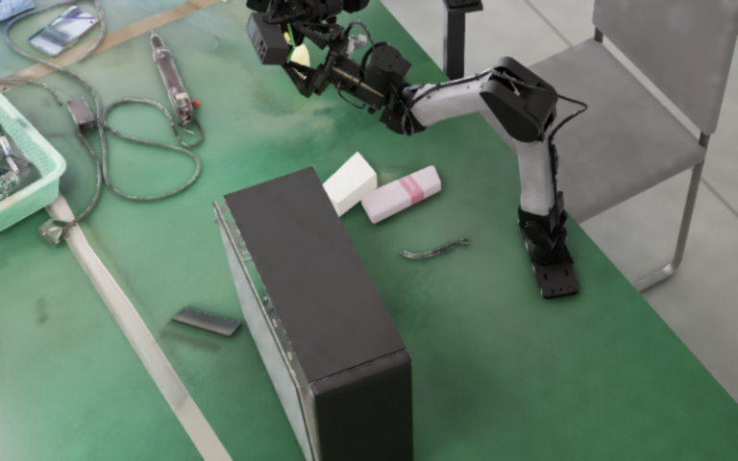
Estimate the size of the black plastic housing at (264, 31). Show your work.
True size ≈ 11.0 cm
Edge pixels: (255, 12), (279, 65)
Apparent size = √((279 − 255)² + (65 − 12)²) = 58 px
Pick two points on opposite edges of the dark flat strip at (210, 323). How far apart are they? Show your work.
True size ≈ 12.0 cm
Edge pixels: (175, 315), (237, 330)
Apparent size = √((237 − 175)² + (330 − 315)²) = 64 px
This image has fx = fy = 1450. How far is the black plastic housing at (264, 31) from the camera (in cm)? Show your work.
Distance from the camera = focal length × true size / apparent size = 1450 × 11.0 / 58 = 275.0 cm
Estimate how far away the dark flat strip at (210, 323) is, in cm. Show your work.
Distance from the camera = focal length × true size / apparent size = 1450 × 12.0 / 64 = 271.9 cm
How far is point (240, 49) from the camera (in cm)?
312.8
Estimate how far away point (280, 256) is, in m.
2.330
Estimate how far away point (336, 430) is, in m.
2.267
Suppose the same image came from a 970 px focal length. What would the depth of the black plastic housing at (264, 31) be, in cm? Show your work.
Distance from the camera = focal length × true size / apparent size = 970 × 11.0 / 58 = 184.0 cm
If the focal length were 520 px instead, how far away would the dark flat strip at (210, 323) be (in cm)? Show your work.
Distance from the camera = focal length × true size / apparent size = 520 × 12.0 / 64 = 97.5 cm
